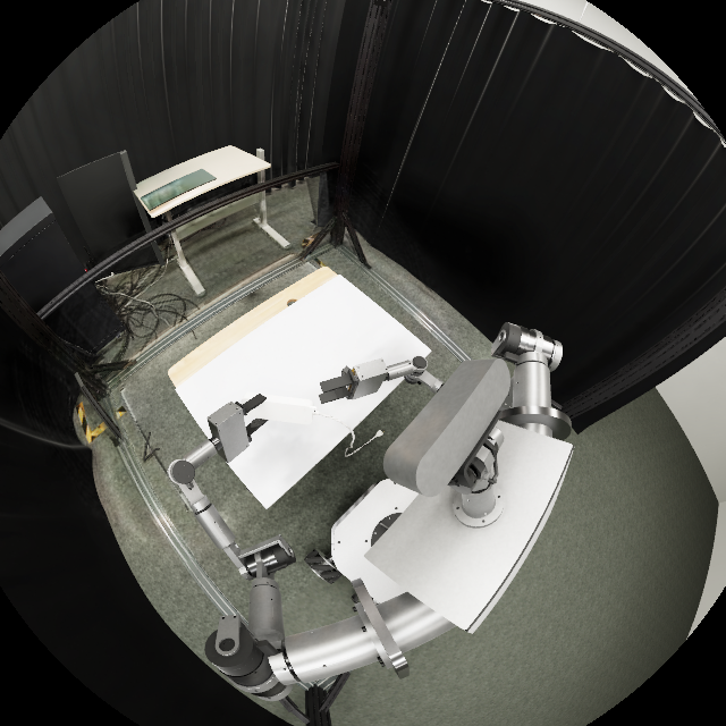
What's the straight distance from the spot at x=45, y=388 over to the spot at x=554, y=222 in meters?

3.14 meters.

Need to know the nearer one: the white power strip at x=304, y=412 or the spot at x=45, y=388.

The white power strip at x=304, y=412.

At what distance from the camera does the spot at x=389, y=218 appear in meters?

2.05 meters.

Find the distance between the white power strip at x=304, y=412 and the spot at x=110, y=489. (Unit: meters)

1.43 meters.

